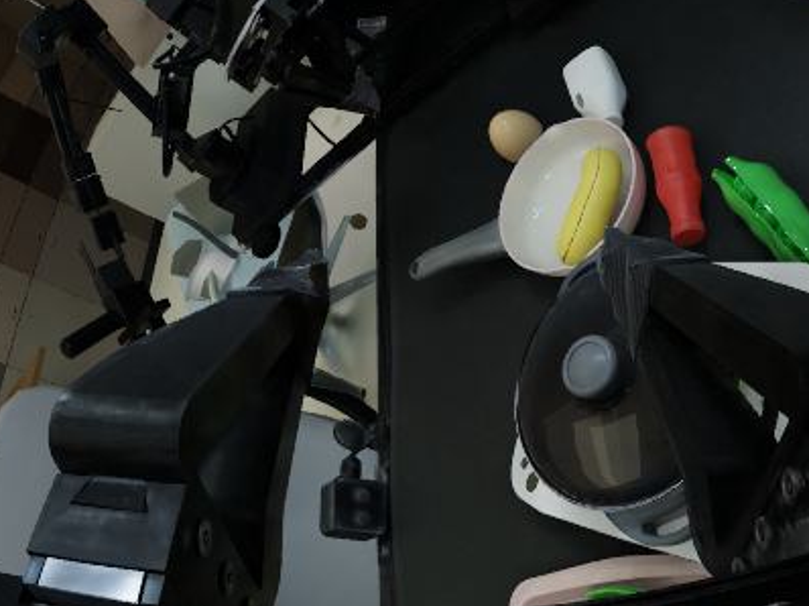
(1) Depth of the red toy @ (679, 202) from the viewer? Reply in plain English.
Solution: The depth is 377 mm.
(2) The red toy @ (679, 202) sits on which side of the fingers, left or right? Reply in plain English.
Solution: right
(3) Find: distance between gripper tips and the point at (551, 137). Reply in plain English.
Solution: Around 347 mm, I'd say.
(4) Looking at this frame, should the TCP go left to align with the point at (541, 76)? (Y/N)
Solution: N.
